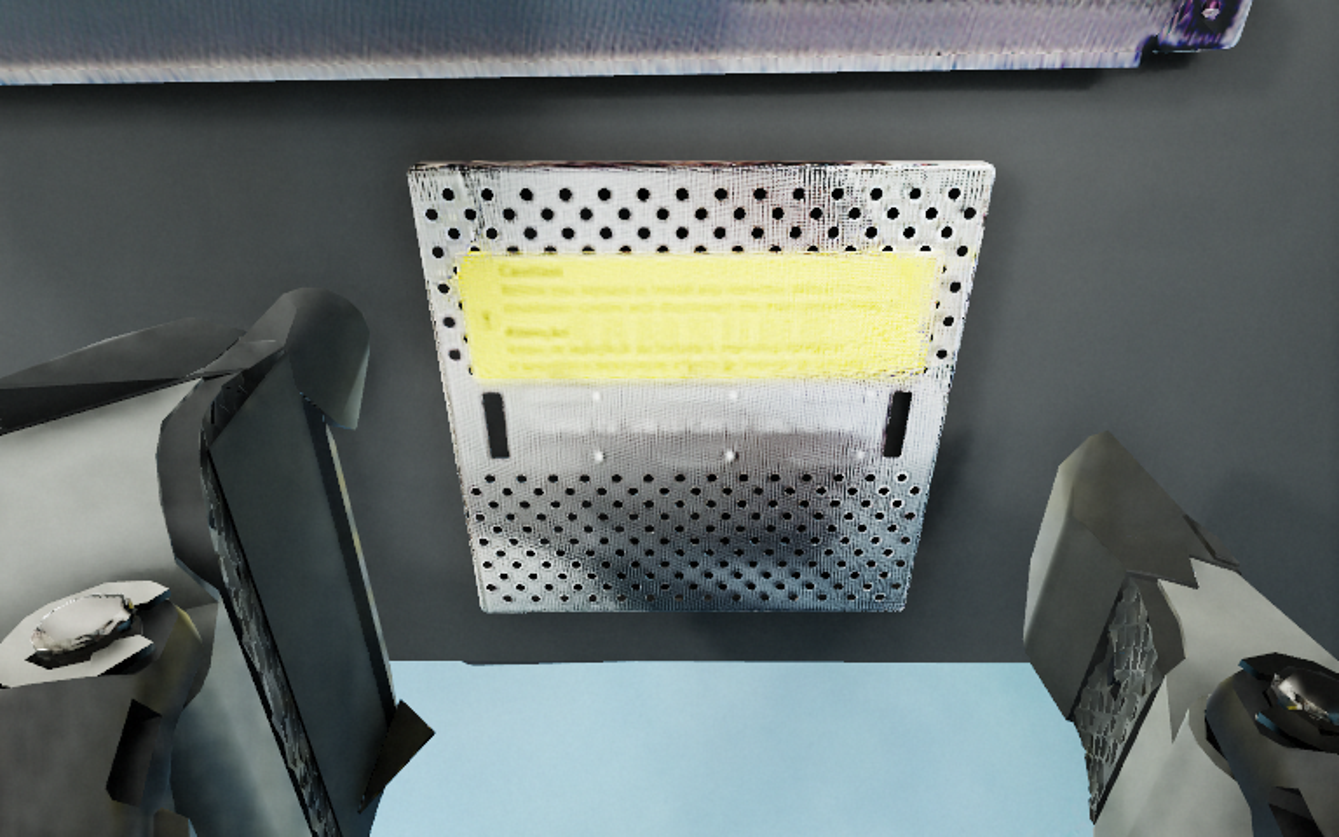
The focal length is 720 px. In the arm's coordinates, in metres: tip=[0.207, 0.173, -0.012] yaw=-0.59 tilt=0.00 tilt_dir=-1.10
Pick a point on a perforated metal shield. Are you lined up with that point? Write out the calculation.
Perforated metal shield: pixel (813, 387)
Spot straight below the gripper: (708, 428)
Offset right in the picture ≈ 0.016 m
Offset up in the picture ≈ 0.007 m
Picture right, in the arm's axes = (cos(yaw), sin(yaw)) = (cos(-0.59), sin(-0.59)) = (0.831, -0.556)
Picture up, in the arm's axes = (-sin(yaw), cos(yaw)) = (0.556, 0.831)
Move = offset right × picture right + offset up × picture up = 0.016 × (0.831, -0.556) + 0.007 × (0.556, 0.831) = (0.017, -0.003) m
Goal = tip + move = (0.207, 0.173) + (0.017, -0.003) = (0.224, 0.170) m
Length of the move = √(0.017² + (-0.003)²) = 0.017 m
Lined up (within 0.02 m)? 0.017 < 0.02, so yes
